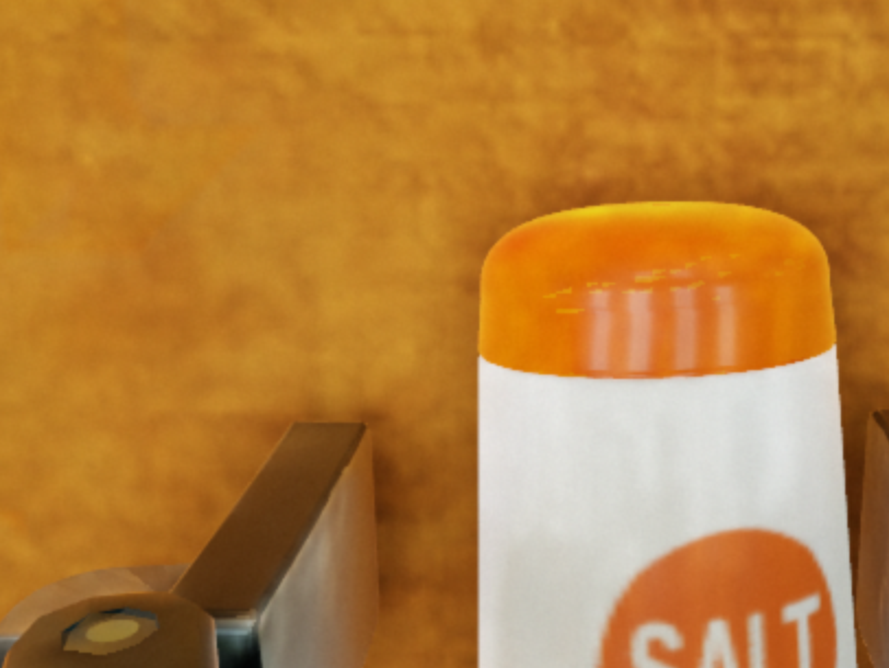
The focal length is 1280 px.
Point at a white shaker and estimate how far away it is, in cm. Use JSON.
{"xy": [730, 485], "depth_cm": 9.3}
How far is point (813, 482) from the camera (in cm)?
9.7
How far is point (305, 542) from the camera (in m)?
0.095
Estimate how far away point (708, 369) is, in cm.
9.2
